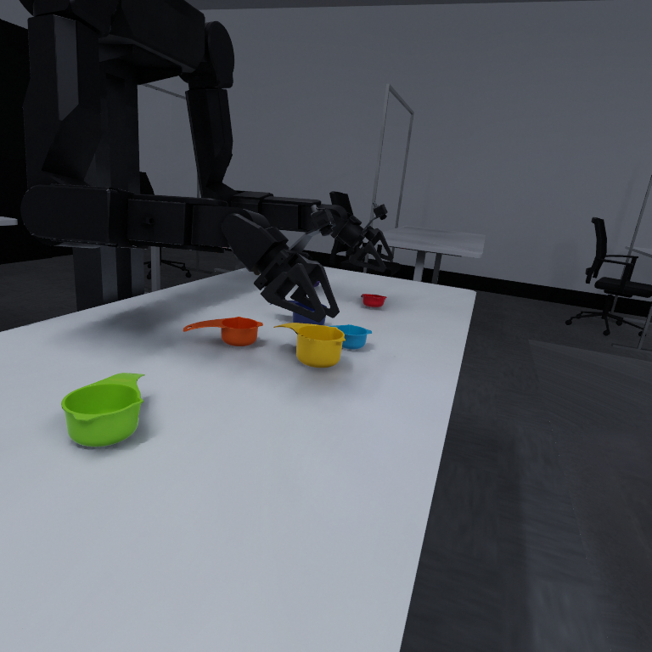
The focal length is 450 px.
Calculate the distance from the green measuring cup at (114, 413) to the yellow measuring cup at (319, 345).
344mm.
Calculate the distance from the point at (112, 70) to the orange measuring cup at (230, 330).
607mm.
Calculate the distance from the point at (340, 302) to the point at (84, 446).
800mm.
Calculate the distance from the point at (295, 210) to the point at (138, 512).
860mm.
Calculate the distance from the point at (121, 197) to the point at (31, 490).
432mm.
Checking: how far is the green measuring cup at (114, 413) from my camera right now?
476mm.
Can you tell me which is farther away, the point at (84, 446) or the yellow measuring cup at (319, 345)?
The yellow measuring cup at (319, 345).
